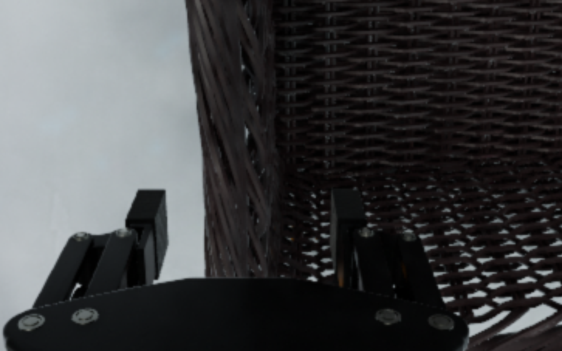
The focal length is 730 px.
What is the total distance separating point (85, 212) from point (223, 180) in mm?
134

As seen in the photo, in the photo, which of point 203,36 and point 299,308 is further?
point 203,36

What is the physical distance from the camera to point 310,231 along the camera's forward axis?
294 millimetres

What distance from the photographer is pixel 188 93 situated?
305 millimetres

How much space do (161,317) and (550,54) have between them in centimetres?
24.3

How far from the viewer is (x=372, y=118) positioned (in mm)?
319

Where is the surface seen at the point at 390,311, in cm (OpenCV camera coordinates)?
(2.2, 2.7, 14.8)

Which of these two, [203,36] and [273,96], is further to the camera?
[273,96]

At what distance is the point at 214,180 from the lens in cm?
20.4

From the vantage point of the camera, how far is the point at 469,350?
0.854ft

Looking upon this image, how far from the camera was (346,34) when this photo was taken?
30.4 centimetres

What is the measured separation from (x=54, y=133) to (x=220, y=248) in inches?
4.80

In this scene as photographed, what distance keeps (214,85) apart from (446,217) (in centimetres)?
15.4

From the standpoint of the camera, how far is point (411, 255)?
17.6 cm

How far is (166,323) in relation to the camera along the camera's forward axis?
14.5 cm

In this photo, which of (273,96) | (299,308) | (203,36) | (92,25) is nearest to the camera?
(299,308)

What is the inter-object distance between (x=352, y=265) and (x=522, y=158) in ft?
0.595

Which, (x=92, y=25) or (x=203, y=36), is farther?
(x=92, y=25)

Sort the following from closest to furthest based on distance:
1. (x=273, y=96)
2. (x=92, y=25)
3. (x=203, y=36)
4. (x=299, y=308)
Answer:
(x=299, y=308)
(x=203, y=36)
(x=273, y=96)
(x=92, y=25)

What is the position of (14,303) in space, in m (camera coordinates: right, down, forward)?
(-0.118, 0.057, 0.327)

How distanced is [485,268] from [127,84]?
16.0 centimetres

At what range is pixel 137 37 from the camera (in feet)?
0.956

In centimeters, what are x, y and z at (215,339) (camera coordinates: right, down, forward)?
(-1.2, 3.1, 14.0)
